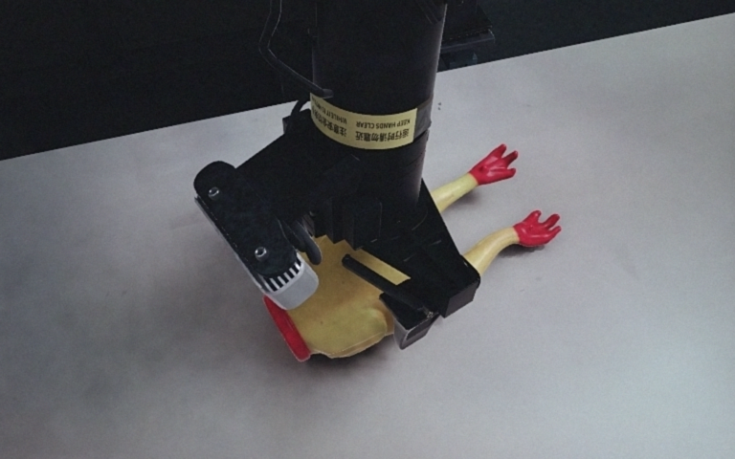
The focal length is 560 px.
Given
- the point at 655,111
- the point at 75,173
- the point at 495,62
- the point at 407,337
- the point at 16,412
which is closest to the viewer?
the point at 407,337

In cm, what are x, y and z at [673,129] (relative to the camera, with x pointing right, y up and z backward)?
(27.1, 8.9, -49.8)

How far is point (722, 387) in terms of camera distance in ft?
1.21

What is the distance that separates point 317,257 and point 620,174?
0.32 metres

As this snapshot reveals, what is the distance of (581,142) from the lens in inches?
19.32

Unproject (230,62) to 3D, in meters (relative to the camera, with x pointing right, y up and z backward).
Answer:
(-0.173, 0.211, -0.708)

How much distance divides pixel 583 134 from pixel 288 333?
319 mm

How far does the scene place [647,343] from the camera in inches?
15.18

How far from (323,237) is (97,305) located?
0.18 meters

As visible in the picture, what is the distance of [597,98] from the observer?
1.707ft

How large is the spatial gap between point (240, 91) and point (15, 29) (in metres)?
0.26

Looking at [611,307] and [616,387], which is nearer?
[616,387]

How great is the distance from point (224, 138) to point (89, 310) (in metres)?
0.18

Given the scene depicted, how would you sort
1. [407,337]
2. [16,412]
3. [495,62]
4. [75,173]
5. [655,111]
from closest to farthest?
1. [407,337]
2. [16,412]
3. [75,173]
4. [655,111]
5. [495,62]

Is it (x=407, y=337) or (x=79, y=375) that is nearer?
(x=407, y=337)

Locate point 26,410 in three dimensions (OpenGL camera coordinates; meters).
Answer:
(-0.222, -0.118, -0.365)

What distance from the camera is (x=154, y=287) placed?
41.5 centimetres

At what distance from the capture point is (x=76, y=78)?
624 mm

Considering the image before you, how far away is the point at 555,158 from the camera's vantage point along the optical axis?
1.577 feet

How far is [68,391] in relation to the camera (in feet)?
1.22

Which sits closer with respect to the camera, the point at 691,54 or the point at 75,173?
the point at 75,173

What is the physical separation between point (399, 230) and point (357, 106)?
0.08 metres

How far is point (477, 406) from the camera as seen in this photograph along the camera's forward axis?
1.190 feet
